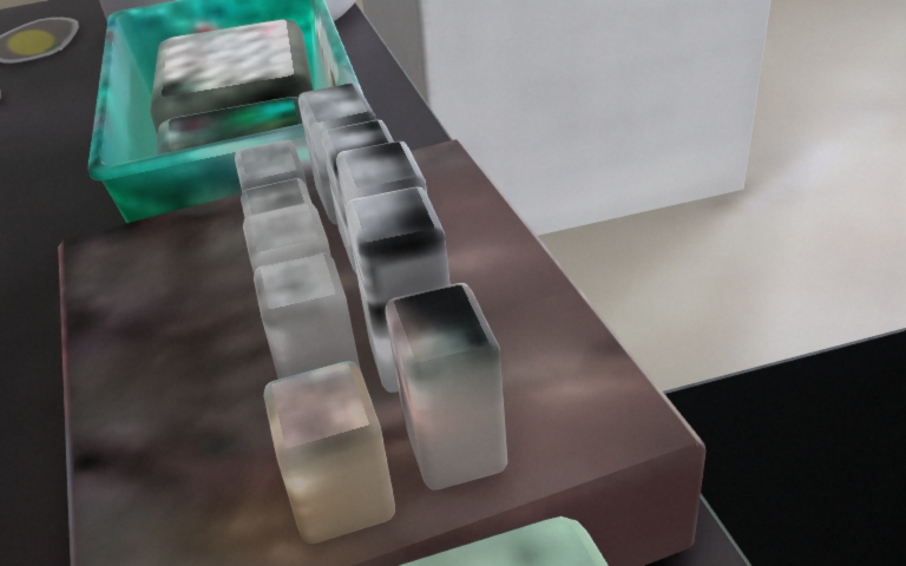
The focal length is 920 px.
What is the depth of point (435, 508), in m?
0.20
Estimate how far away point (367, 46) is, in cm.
48.5
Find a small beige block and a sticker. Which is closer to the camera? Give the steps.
Small beige block: pixel (346, 478), depth: about 18.1 cm
Sticker: pixel (40, 37), depth: about 52.9 cm
Depths: 18.1 < 52.9
Closer: small beige block
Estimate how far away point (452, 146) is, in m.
0.32
